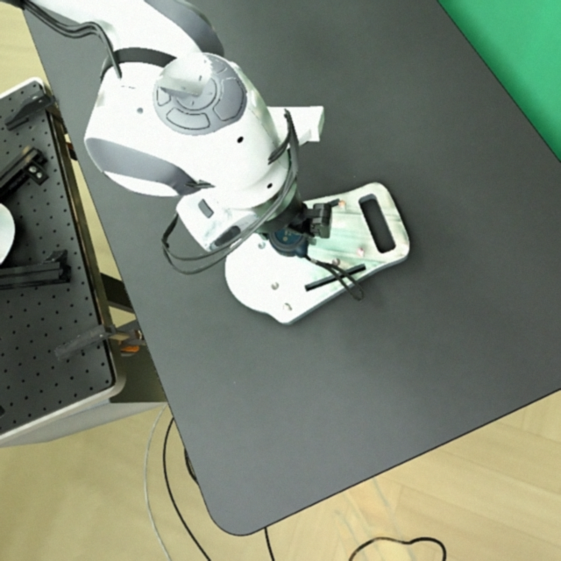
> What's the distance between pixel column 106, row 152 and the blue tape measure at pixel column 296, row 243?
31.1 centimetres
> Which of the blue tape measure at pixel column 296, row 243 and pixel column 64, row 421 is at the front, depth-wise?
The blue tape measure at pixel column 296, row 243
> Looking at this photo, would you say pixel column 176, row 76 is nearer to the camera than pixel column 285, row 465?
Yes
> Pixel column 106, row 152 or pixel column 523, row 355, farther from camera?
Pixel column 523, row 355
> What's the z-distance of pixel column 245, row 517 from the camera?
70.4 centimetres
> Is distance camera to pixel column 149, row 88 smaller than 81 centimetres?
Yes
